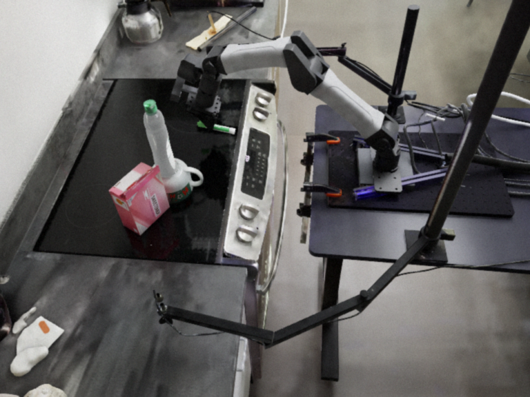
Input: Check whether the width of the pink sweetener box is under 8 centimetres.
A) Yes B) No
Output: B
Input: Which of the steel carafe or the plastic bottle at 161,138 is the shorter distance from the camera?
A) the plastic bottle B) the steel carafe
Output: A
Input: Let me know the depth of the pink sweetener box.
A) 56.6 centimetres B) 120.6 centimetres C) 256.9 centimetres
Output: B
